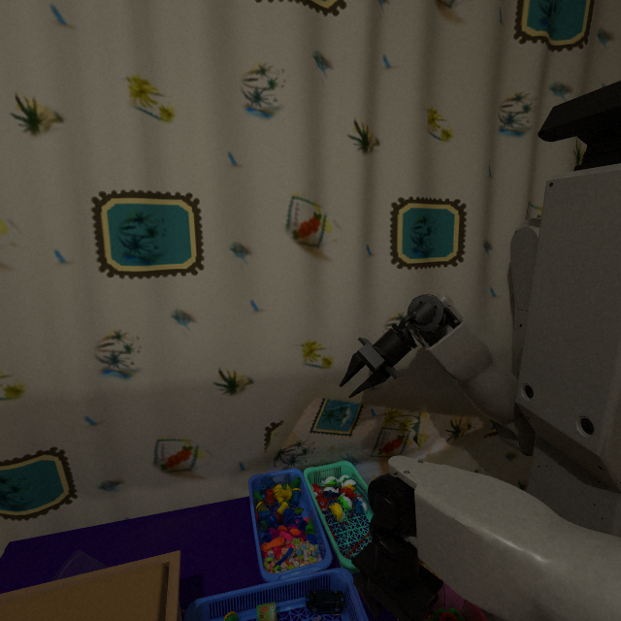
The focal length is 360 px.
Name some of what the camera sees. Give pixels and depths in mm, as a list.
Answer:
- blue basket [202,610]: 582 mm
- green basket [344,469]: 915 mm
- black toy car [336,602]: 606 mm

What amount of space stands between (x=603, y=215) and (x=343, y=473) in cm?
76.2

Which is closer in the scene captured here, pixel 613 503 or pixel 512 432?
pixel 613 503

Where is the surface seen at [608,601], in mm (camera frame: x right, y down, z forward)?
(223, 217, 268)

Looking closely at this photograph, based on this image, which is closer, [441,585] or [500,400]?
[441,585]

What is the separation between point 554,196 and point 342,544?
76.3 centimetres

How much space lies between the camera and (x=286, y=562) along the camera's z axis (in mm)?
687

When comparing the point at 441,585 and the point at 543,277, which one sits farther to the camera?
the point at 543,277

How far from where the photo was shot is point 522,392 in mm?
685

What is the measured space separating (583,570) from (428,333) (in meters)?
0.481

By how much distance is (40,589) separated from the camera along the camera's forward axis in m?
0.512

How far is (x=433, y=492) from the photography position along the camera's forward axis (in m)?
0.386

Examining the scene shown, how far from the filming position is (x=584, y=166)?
1.807 ft

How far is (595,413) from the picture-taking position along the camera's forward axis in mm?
539

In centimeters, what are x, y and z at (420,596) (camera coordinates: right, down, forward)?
(13.8, 35.9, 45.0)

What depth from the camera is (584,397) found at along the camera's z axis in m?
0.555

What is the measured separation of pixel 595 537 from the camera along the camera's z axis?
30.8 cm

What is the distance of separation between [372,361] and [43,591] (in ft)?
1.917
